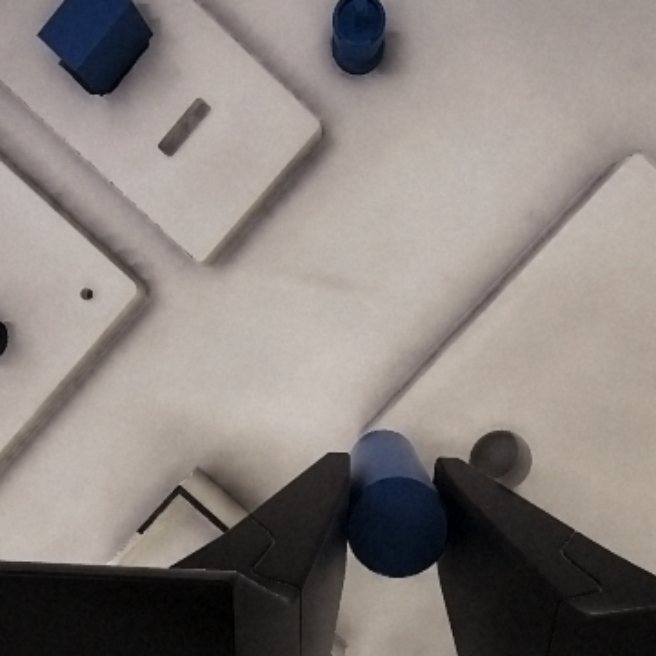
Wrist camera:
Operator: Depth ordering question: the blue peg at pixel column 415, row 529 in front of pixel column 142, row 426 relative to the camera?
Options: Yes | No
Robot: Yes
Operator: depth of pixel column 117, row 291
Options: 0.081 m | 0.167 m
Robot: 0.167 m
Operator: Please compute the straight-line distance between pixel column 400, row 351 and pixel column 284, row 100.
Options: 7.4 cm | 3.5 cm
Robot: 7.4 cm
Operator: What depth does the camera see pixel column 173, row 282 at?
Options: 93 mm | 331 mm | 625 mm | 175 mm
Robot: 175 mm
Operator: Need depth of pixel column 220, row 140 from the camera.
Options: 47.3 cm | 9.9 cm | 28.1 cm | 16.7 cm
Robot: 16.7 cm
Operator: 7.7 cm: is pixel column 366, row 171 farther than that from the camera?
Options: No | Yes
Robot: Yes
